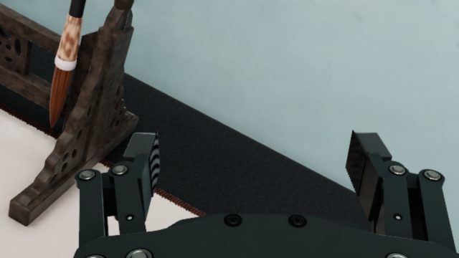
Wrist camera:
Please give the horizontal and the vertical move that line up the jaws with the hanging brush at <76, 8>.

10.3 cm to the left and 2.1 cm up.

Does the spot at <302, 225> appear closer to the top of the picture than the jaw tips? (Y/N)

N.

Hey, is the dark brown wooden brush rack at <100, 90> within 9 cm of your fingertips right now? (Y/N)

N.

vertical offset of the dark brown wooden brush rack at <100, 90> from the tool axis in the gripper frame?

Move the gripper 3.5 cm down.

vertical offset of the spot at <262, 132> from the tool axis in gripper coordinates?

Shift 16.5 cm down.

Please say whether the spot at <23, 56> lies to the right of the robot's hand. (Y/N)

N.

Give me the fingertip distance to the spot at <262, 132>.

33.9 cm away.

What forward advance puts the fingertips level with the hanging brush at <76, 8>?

12.5 cm or so.

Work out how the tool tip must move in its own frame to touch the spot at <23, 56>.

It's 15.8 cm to the left, 2.2 cm down and 15.6 cm forward.

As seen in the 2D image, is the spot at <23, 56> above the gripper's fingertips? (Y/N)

Y.

